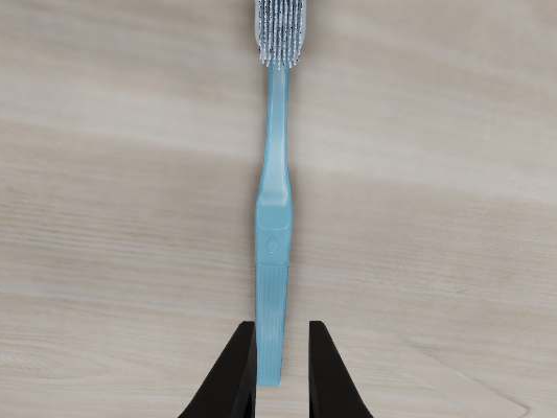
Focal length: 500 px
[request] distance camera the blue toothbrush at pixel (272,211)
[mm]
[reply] 160 mm
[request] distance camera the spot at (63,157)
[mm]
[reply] 157 mm
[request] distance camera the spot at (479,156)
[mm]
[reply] 151 mm
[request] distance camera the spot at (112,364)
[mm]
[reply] 230 mm
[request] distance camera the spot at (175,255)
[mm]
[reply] 183 mm
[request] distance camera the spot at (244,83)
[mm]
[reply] 139 mm
